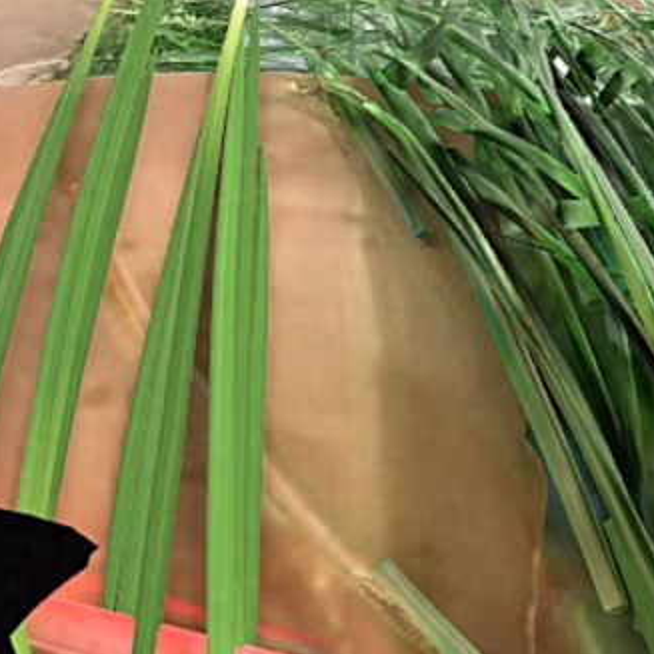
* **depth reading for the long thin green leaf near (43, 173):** 22 centimetres.
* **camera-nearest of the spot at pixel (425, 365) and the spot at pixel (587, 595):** The spot at pixel (587, 595).
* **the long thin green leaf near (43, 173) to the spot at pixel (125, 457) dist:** 11 centimetres.
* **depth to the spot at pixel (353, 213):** 22 centimetres.
